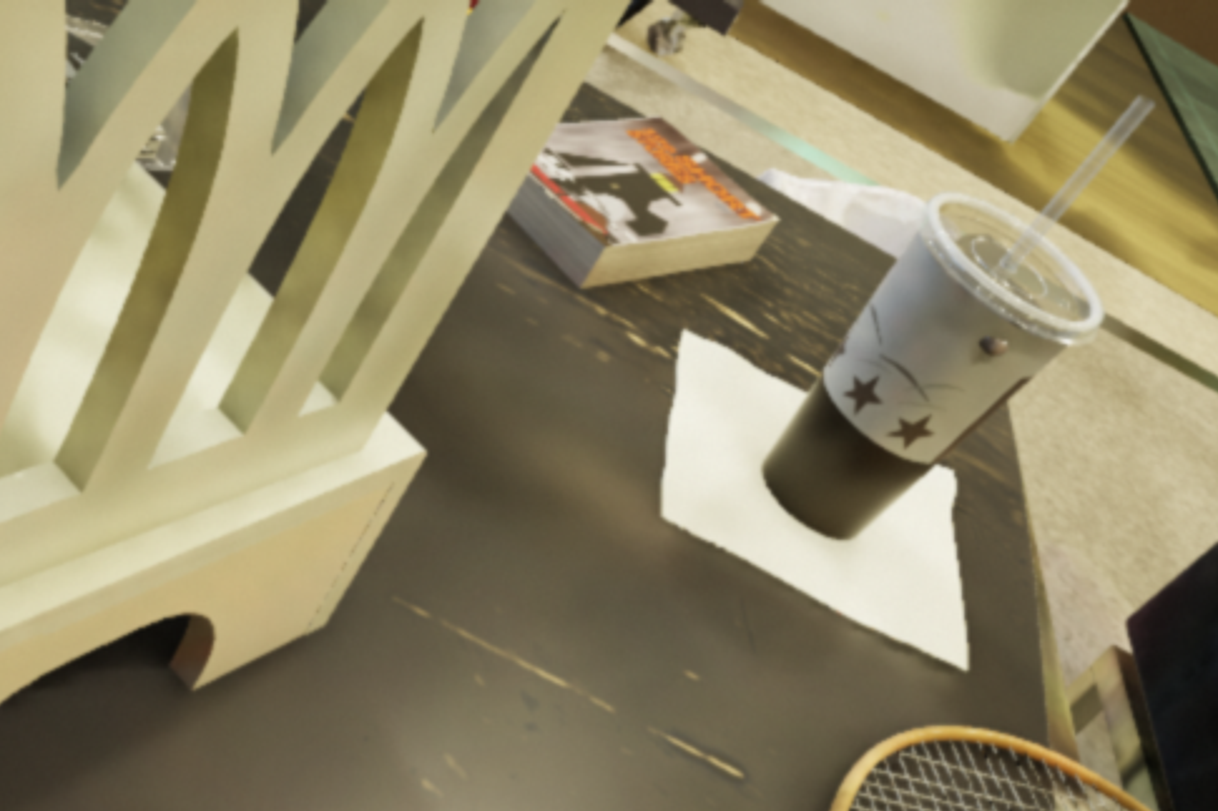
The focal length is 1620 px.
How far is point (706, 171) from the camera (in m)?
0.963
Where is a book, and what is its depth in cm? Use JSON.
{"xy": [634, 189], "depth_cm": 89.9}
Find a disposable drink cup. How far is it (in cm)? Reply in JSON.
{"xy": [905, 355], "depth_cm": 71.3}
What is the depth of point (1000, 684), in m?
0.762
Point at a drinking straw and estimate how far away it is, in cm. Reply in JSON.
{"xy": [1126, 126], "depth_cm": 66.2}
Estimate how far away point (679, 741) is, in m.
0.627
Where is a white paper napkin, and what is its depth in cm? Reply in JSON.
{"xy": [701, 465], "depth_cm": 77.5}
